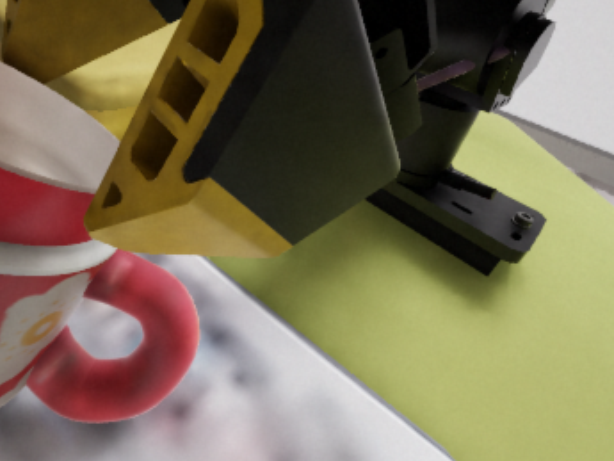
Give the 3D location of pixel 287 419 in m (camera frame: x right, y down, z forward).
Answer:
(-0.010, 0.067, 0.151)

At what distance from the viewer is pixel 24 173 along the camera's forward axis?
0.232 feet

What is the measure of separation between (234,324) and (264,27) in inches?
5.69

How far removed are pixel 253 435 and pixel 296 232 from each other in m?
0.094

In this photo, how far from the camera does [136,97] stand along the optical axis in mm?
280

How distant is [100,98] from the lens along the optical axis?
0.261m

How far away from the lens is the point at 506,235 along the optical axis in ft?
0.873

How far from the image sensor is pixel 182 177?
5.7 cm

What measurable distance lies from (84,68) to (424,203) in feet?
0.918

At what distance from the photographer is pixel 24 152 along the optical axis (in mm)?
128

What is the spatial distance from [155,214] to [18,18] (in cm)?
11.4

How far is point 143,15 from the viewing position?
0.139 metres

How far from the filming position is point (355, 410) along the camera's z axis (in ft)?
0.531

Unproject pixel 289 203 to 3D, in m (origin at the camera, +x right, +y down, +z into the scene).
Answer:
(-0.004, -0.006, 0.073)

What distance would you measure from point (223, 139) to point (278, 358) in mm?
133

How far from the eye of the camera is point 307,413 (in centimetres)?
15.5

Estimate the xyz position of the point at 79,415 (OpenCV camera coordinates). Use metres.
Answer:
(-0.072, 0.056, 0.117)
